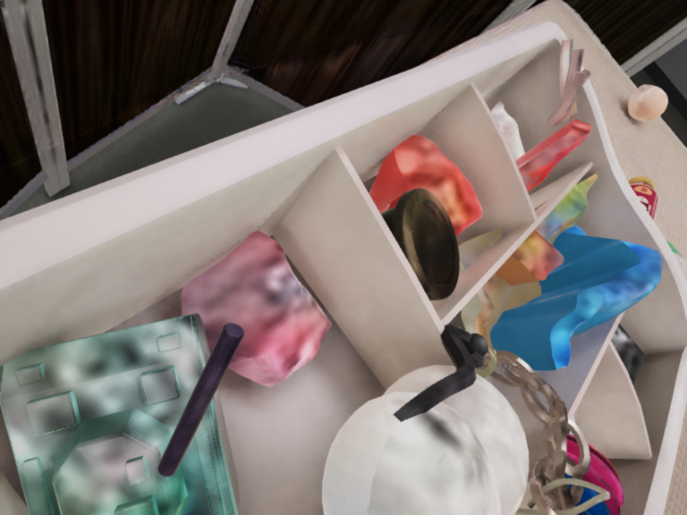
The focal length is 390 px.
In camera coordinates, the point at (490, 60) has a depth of 0.113 m.
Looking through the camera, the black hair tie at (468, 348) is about 0.090 m away.
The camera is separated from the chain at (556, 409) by 0.096 m.
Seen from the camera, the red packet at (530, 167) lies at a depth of 0.126 m.
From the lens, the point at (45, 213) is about 0.049 m away.
